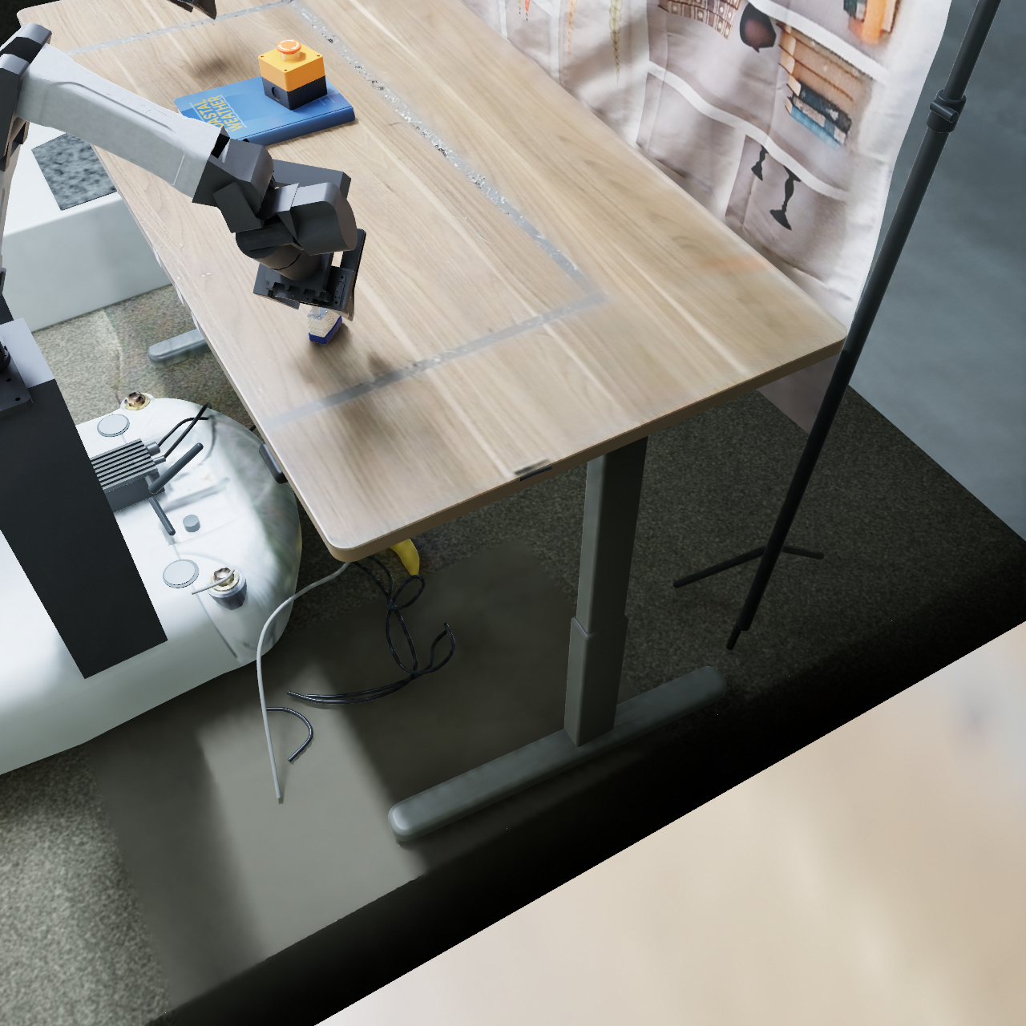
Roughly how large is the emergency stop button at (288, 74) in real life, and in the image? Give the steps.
Actual size ≈ 10.1 cm
Endpoints: (262, 80), (324, 68)
Size in the image = √((324 − 262)² + (80 − 68)²) = 63 px
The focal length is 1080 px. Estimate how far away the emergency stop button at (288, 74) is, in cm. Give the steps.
Distance = focal length × actual size / size in the image = 1080 × 10.1 / 63 = 173.1 cm
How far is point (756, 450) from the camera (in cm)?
244.6
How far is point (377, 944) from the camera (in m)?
1.735
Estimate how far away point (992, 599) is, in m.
2.177
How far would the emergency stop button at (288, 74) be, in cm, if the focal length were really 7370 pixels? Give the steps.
Distance = focal length × actual size / size in the image = 7370 × 10.1 / 63 = 1181.5 cm
